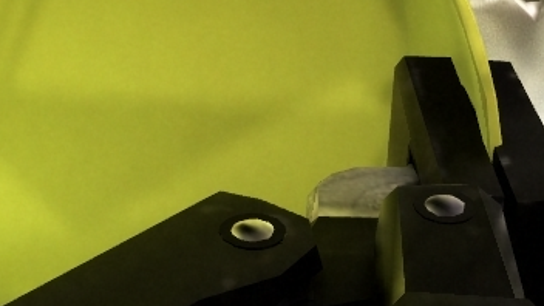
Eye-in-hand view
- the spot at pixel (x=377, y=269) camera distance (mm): 123
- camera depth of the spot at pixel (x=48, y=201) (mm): 210
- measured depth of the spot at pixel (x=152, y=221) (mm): 208
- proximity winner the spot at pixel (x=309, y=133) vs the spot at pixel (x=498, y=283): spot at pixel (x=498, y=283)
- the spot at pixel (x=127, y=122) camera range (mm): 202
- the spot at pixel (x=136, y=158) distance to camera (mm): 204
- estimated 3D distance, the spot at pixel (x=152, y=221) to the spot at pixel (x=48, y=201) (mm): 16
